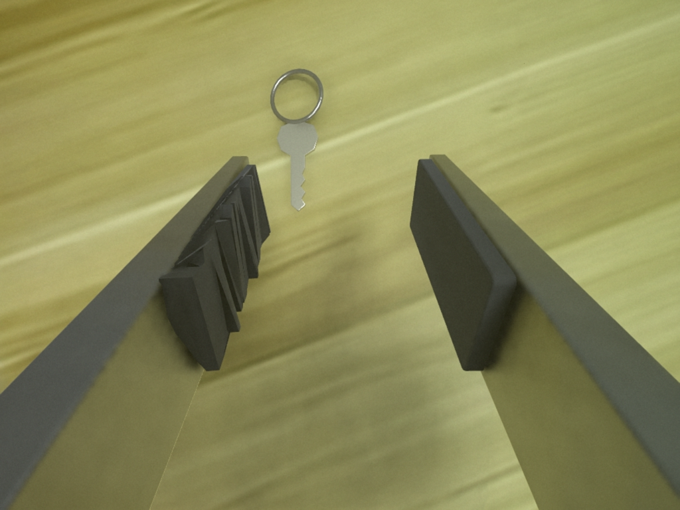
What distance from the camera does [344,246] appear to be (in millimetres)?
153

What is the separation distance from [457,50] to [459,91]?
2.3cm

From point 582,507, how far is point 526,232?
0.143 metres

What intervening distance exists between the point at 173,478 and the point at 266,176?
138 millimetres

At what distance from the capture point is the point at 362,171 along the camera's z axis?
0.158 meters

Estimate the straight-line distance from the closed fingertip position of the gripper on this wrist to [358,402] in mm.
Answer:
99

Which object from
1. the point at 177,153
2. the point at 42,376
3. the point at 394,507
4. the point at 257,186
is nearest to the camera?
the point at 42,376

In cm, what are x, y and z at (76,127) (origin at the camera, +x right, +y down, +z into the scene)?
(-12.9, -6.2, 16.1)

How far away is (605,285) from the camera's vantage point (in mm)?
151

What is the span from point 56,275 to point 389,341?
155 mm

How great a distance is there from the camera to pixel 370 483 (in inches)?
5.50

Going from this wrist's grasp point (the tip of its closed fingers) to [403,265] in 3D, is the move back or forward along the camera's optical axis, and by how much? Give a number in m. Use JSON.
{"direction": "forward", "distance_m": 0.066}

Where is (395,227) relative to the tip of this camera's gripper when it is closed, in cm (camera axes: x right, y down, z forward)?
(2.6, 0.3, 6.9)

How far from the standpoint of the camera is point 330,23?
0.552ft

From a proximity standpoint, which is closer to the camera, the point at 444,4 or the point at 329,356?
the point at 329,356

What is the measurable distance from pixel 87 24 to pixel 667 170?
29.6cm

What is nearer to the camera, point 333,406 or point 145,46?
point 333,406

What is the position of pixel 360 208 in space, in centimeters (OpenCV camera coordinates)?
(1.0, -2.2, 15.5)

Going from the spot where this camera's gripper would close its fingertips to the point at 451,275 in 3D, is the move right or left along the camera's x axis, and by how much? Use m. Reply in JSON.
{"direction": "right", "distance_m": 0.019}

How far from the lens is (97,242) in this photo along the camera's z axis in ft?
0.504

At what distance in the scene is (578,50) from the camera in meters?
0.166

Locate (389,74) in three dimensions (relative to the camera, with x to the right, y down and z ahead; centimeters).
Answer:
(2.5, -9.0, 16.4)

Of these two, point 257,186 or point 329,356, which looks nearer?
point 257,186

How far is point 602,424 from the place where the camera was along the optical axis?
2.8 centimetres

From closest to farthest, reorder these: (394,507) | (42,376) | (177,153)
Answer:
1. (42,376)
2. (394,507)
3. (177,153)

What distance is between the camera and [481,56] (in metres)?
0.166
